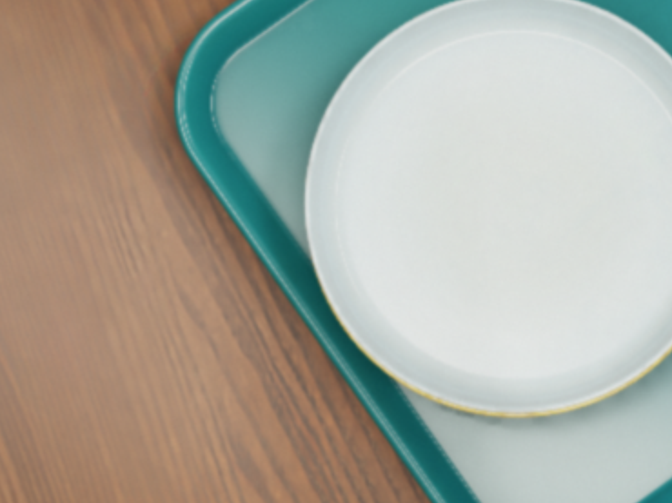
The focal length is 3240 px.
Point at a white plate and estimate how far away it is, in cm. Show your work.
Location: (476, 246)
Edges: (367, 352), (666, 52)
Span in pixels = √((666 − 367)² + (352 − 52)²) = 424 px
Physical span ≈ 18.5 cm
Distance from the camera = focal length × physical span / span in pixels = 3240 × 18.5 / 424 = 141.4 cm
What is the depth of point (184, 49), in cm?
146.0
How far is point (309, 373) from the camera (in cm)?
144.2
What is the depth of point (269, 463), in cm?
143.8
